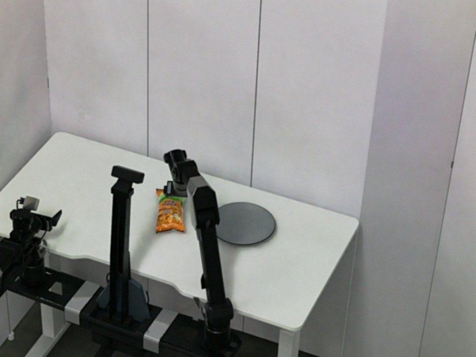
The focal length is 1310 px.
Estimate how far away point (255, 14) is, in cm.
421.2
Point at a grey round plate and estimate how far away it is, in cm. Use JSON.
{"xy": [240, 219], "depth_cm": 446.6}
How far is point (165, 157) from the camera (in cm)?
420.8
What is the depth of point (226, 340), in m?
4.123
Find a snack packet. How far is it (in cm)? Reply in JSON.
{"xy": [170, 221], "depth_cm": 439.5}
